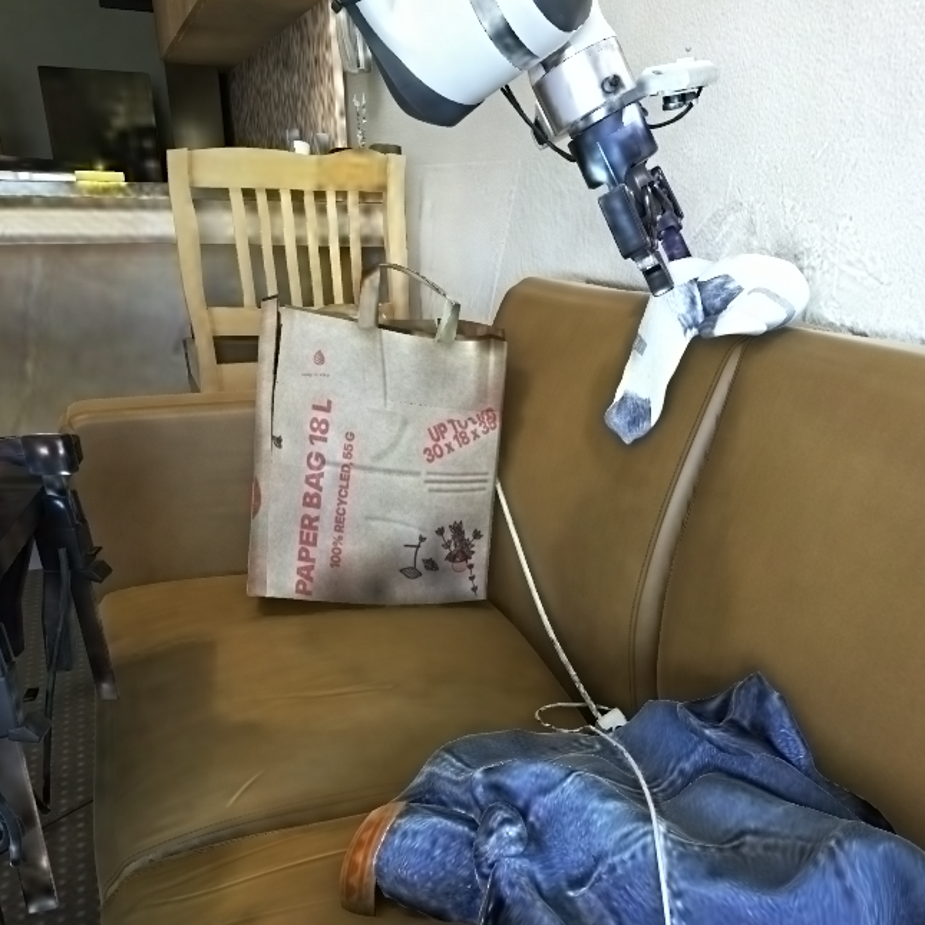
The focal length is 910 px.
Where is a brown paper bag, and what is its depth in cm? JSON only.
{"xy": [324, 509], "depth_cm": 110.5}
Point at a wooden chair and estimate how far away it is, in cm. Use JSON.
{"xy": [214, 353], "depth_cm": 193.2}
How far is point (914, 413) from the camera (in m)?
0.671
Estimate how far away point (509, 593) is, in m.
1.227
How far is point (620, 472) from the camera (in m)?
0.965
